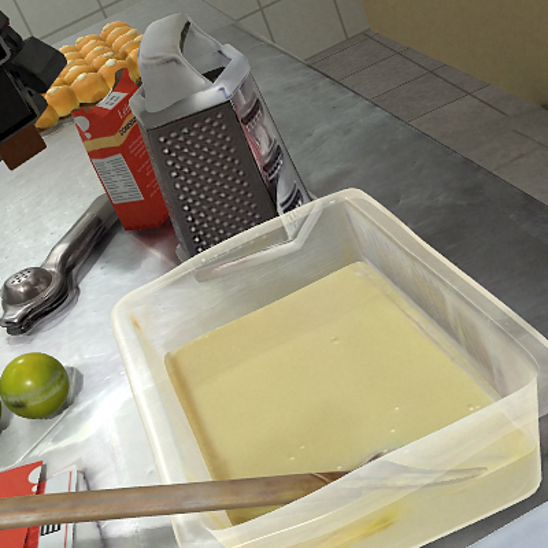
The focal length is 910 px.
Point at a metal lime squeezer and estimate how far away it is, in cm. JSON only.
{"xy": [29, 296], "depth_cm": 82.0}
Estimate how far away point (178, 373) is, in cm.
59.1
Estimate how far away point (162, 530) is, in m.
0.53
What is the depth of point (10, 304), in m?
0.83
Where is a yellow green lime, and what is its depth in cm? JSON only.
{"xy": [44, 385], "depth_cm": 65.5}
